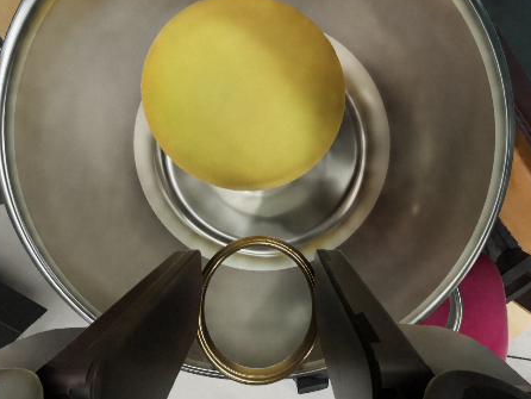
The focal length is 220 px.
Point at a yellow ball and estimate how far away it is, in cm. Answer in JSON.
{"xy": [235, 124], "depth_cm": 5.1}
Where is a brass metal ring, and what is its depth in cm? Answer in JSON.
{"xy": [250, 378], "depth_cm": 5.5}
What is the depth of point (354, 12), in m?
0.07
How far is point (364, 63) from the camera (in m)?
0.09
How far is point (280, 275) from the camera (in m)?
0.12
